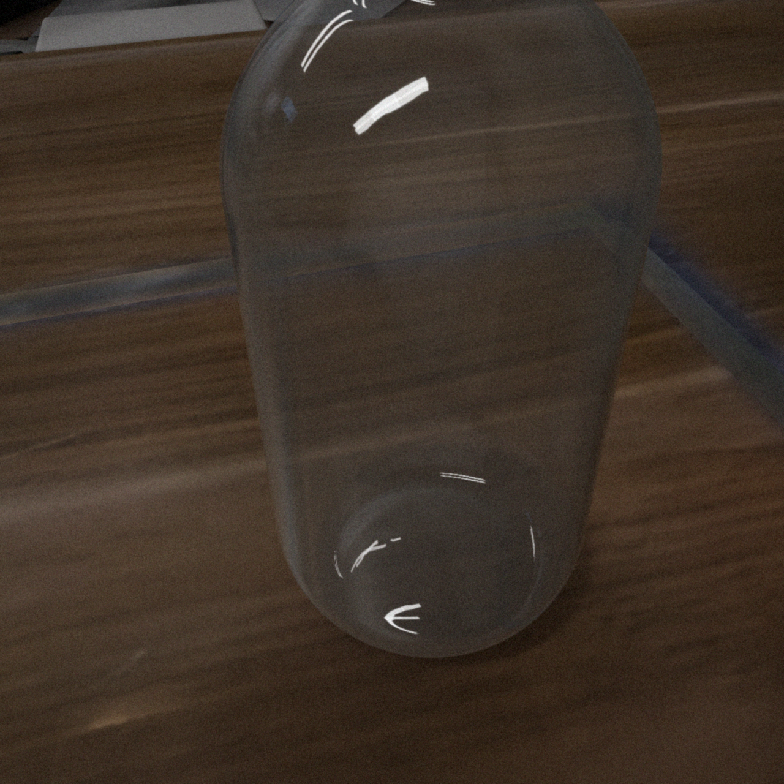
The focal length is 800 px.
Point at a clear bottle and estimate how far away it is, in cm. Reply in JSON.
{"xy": [488, 162], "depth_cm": 8.6}
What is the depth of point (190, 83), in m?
0.397
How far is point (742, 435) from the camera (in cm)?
20.2
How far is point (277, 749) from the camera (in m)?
0.143
